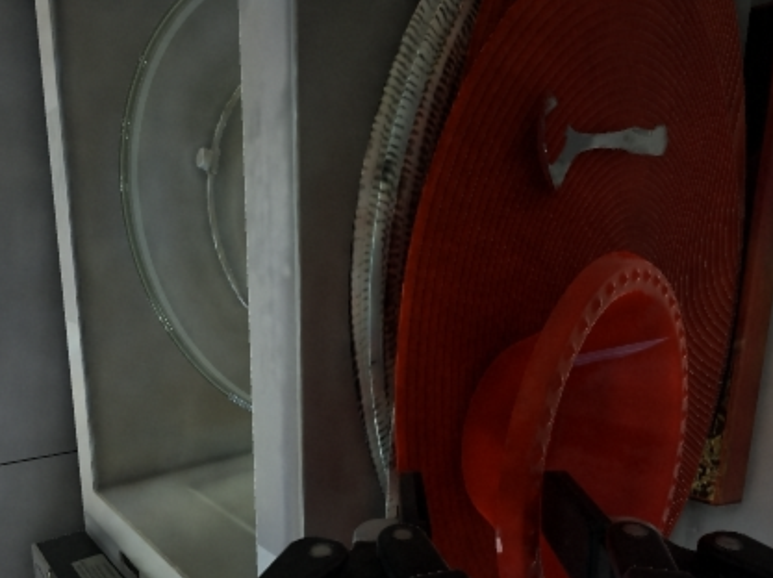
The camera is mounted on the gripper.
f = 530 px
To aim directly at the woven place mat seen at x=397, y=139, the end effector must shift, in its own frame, up.
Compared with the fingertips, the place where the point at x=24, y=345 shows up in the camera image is higher.
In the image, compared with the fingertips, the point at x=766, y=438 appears higher.
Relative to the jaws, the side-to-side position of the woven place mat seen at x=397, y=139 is 1 inch left.
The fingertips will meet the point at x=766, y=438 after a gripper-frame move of 13 inches right, 3 inches down and 12 inches forward.
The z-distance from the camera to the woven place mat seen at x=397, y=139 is 7 inches.
